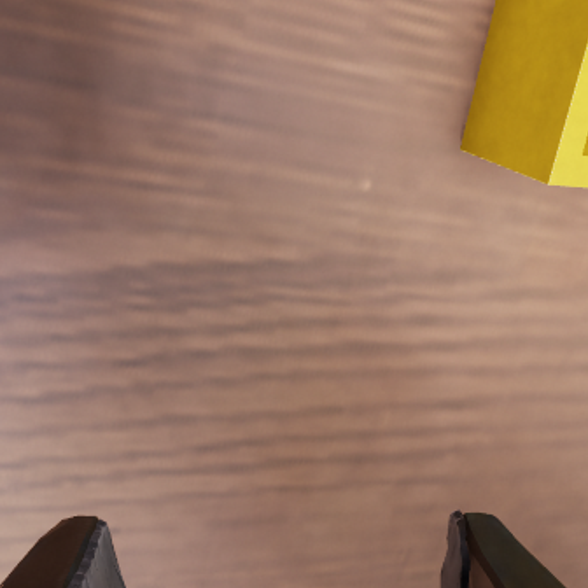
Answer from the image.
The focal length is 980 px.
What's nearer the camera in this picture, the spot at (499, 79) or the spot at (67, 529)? The spot at (67, 529).
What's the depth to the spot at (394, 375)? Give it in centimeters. 30.3 centimetres.
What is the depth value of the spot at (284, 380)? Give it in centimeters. 28.6 centimetres.
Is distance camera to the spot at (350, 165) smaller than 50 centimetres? Yes.
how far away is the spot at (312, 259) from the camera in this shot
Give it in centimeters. 27.5 centimetres.
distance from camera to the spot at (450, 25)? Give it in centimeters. 26.8 centimetres.
